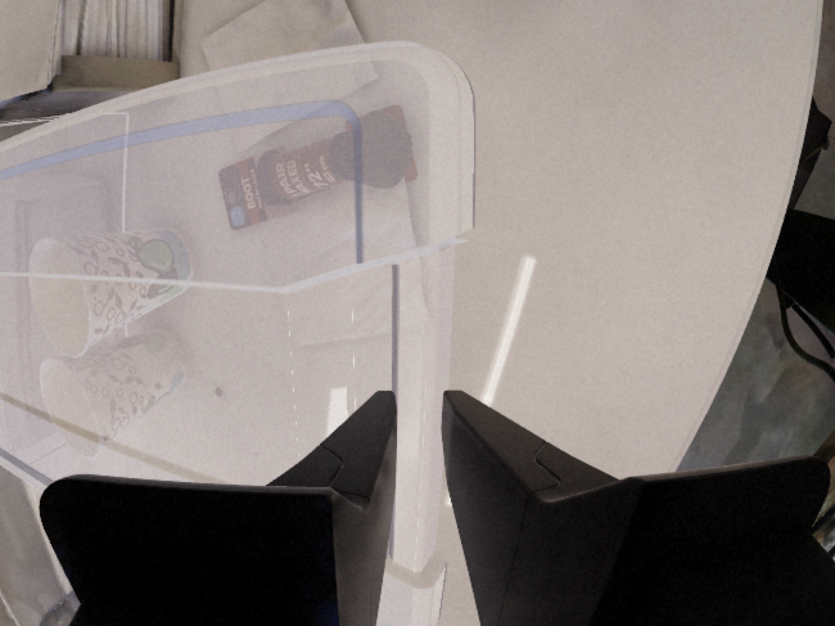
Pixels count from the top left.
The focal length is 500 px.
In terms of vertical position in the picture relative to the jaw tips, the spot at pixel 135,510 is further down.
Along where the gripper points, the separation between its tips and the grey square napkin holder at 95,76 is 21 centimetres.
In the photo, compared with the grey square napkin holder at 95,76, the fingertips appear lower.
